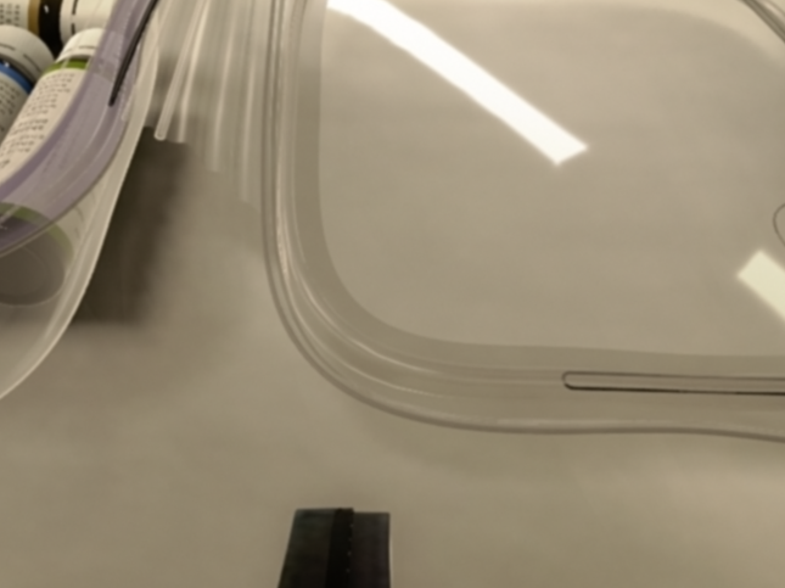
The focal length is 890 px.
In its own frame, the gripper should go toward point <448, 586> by 2 cm right and 2 cm down.
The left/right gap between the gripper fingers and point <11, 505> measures 6 cm left.
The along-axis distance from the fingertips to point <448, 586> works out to 3 cm.
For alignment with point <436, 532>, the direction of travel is right.
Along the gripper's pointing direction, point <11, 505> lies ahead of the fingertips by 4 cm.
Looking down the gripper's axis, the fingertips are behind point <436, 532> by 4 cm.
